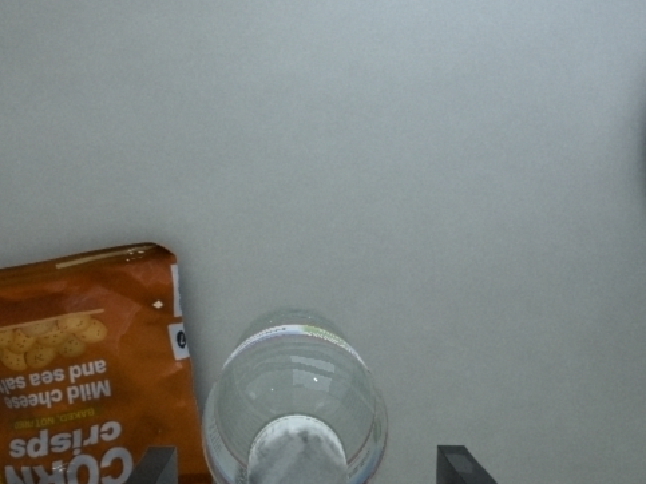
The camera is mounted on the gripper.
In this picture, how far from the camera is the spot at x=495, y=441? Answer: It's about 40.1 centimetres away.
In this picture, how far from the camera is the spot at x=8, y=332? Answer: It's about 35.8 centimetres away.
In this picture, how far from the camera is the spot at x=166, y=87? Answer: It's about 39.3 centimetres away.
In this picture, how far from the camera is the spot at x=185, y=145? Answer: It's about 39.3 centimetres away.
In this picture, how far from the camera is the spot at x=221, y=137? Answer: It's about 39.4 centimetres away.
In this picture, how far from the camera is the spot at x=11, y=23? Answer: It's about 38.9 centimetres away.
